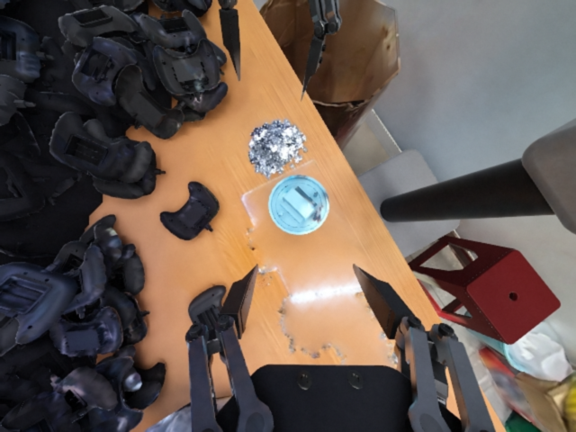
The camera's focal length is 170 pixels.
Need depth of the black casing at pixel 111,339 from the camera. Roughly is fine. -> Roughly 32 centimetres
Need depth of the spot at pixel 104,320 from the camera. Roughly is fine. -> Roughly 32 centimetres
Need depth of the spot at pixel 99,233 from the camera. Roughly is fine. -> Roughly 34 centimetres
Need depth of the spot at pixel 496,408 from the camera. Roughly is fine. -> Roughly 103 centimetres
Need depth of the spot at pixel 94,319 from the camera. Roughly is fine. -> Roughly 31 centimetres
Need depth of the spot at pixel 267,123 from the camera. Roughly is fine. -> Roughly 40 centimetres
